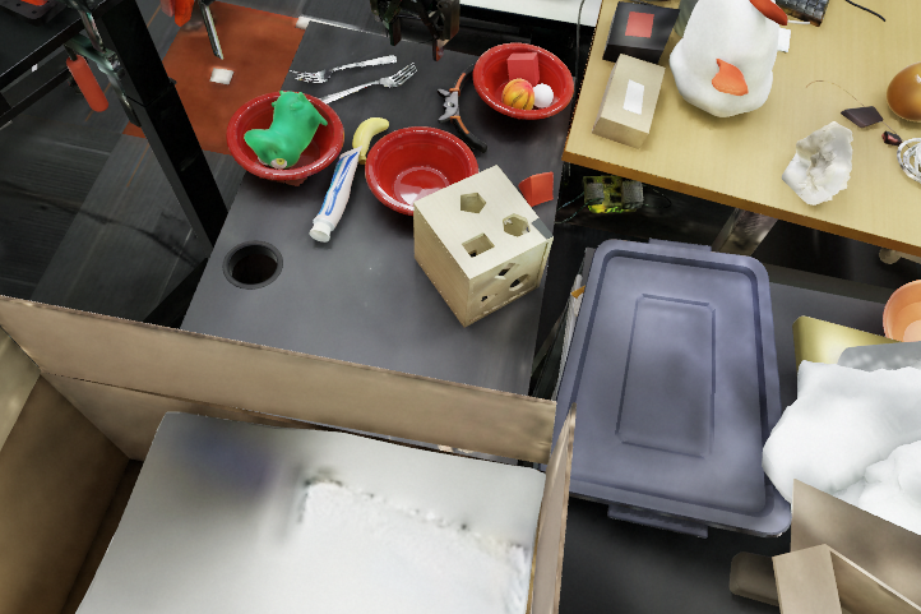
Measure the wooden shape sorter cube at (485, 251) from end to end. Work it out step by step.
Real span: about 20.0 cm
Endpoints: (449, 185), (513, 301)
Span in pixels = sqrt((513 - 449)^2 + (301 - 185)^2) = 132 px
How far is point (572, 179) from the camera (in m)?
2.167
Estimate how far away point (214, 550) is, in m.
0.632
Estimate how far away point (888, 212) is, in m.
1.261
